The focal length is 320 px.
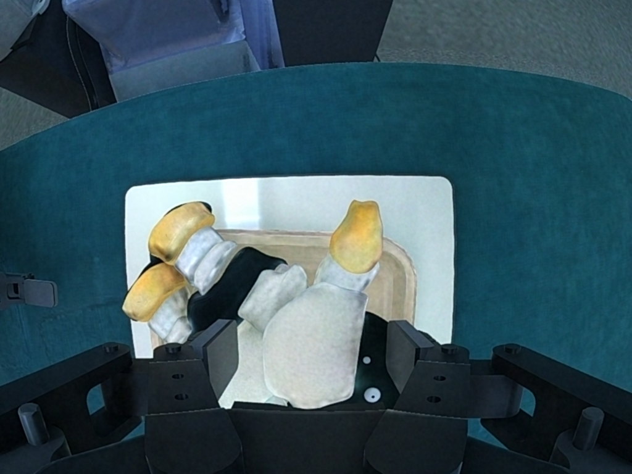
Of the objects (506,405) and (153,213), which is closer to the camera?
(506,405)

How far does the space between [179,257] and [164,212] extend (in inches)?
4.91

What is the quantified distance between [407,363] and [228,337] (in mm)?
65

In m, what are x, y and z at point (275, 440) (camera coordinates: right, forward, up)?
(-0.007, 0.045, -0.033)

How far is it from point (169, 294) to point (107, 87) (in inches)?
22.55

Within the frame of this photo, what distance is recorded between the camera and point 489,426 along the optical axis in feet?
0.236

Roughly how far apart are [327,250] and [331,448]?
0.519ft

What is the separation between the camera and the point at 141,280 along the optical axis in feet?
0.479

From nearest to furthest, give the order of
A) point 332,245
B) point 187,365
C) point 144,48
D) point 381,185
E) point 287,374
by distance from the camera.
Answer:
point 187,365, point 287,374, point 332,245, point 381,185, point 144,48

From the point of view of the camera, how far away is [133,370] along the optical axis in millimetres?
75

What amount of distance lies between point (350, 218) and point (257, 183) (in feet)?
0.432

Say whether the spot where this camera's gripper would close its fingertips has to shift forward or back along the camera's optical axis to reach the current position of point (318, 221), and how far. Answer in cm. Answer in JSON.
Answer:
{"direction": "forward", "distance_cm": 13.3}

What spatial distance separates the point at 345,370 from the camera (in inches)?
4.81

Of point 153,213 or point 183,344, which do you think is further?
point 153,213

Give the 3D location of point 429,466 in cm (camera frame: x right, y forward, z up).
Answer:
(1.2, 2.7, -2.5)

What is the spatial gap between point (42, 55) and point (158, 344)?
18.58 inches

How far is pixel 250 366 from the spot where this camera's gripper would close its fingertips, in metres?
0.036

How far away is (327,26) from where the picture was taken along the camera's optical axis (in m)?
0.356

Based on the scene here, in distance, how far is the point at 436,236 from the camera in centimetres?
25.8

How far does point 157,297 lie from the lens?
0.148m

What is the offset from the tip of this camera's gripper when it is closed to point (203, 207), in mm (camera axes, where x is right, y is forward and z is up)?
(-58, 38, 60)

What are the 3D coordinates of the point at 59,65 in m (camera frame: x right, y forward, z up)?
(-0.410, 0.348, 0.274)

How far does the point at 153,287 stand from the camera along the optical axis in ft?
0.479

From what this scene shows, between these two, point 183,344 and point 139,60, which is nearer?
point 183,344

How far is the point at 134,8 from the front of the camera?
295 millimetres

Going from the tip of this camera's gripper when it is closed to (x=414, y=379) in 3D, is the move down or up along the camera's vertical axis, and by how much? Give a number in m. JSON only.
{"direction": "up", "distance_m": 0.017}

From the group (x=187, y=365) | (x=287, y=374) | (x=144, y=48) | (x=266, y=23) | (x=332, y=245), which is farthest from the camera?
(x=266, y=23)
